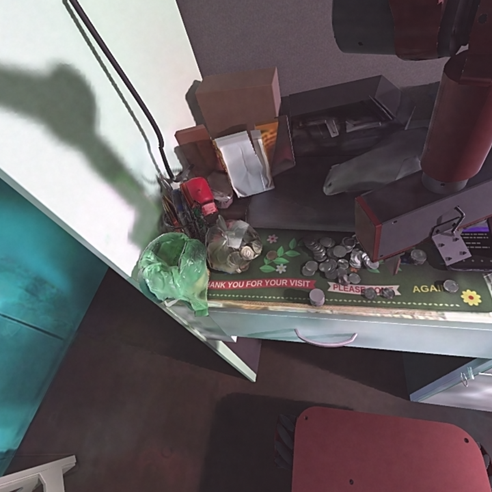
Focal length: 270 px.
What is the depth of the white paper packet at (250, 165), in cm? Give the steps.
Actual size ~ 9.1 cm
Edges: (226, 172), (267, 161)
Size in the image = sqrt((267 - 226)**2 + (172 - 161)**2) = 42 px
Depth = focal length * actual size / size in the image = 270 * 9.1 / 42 = 58.5 cm
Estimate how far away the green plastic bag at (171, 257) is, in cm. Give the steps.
Actual size ~ 13.1 cm
Edges: (171, 232), (173, 304)
Size in the image = sqrt((173 - 171)**2 + (304 - 232)**2) = 72 px
Depth = focal length * actual size / size in the image = 270 * 13.1 / 72 = 49.1 cm
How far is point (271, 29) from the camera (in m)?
0.614
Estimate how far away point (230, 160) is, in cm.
55.4
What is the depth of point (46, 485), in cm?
106.0
